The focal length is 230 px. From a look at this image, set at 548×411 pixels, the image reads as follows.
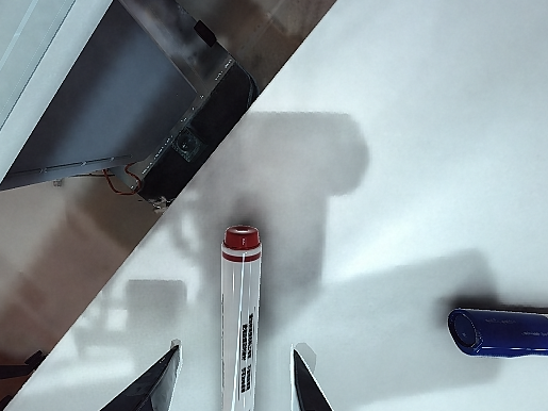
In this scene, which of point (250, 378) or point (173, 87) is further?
point (173, 87)

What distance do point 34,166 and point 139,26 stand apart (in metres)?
0.246

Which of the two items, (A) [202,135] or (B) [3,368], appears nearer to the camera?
(A) [202,135]

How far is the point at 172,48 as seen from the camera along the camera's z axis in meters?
0.616

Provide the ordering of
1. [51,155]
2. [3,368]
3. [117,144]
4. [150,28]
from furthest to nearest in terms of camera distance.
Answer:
1. [3,368]
2. [150,28]
3. [117,144]
4. [51,155]

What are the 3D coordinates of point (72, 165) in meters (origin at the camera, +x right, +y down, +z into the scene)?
(-0.358, -0.070, 0.367)

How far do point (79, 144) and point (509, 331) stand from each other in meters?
0.505

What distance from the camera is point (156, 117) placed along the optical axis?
514 millimetres

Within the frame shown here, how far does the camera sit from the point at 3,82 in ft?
0.292

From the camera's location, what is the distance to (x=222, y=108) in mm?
652

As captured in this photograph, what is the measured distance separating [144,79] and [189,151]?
267mm

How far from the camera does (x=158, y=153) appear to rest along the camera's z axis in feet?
2.211

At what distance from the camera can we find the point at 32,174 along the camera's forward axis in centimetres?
30.1

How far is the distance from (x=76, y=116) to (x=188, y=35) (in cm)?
46.2

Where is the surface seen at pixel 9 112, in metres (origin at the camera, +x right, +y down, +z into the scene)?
(-0.125, -0.043, 0.096)

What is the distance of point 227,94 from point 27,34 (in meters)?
0.612

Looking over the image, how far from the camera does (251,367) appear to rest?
0.094 meters

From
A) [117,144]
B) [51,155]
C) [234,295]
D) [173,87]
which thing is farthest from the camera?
[173,87]

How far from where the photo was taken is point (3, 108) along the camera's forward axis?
9.4 cm

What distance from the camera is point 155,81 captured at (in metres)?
0.401

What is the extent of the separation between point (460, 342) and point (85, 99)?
434 mm

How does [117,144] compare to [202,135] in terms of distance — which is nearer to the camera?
[117,144]

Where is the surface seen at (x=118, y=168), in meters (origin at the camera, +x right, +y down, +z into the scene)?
(-0.506, -0.116, 0.681)
